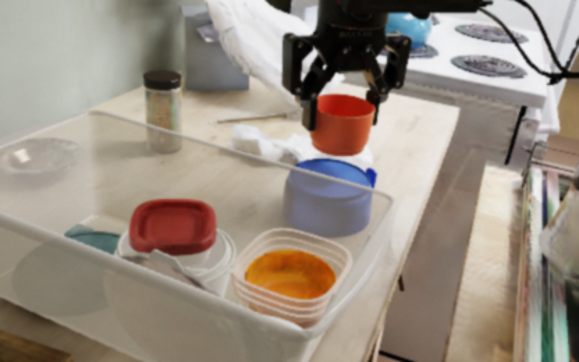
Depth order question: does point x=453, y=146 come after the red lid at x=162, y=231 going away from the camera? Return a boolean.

True

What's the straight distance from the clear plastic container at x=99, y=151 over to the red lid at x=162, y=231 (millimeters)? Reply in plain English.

The straight-line distance between the clear plastic container at x=99, y=151 and the red lid at x=162, y=231 is 190 millimetres.

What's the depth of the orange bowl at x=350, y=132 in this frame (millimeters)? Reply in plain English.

In camera coordinates, the orange bowl at x=350, y=132 has a depth of 561 millimetres.

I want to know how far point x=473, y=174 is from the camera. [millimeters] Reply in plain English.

Relative to the camera, point x=473, y=174 sits at a depth of 1248 millimetres.

